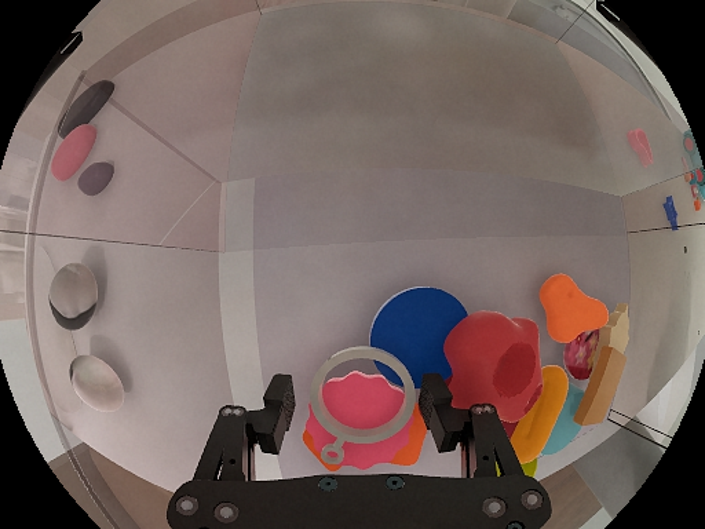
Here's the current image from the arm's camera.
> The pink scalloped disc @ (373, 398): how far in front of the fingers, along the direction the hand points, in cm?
1.0 cm
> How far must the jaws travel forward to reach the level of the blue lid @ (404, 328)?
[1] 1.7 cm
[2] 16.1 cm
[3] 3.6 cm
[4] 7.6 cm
[1] 1.7 cm
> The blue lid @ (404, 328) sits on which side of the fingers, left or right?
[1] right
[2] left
[1] right
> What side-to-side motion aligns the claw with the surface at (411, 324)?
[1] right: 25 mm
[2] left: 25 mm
[1] right: 25 mm
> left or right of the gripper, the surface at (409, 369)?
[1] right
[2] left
[1] right
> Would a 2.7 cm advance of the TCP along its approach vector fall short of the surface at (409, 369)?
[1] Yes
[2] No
[2] No
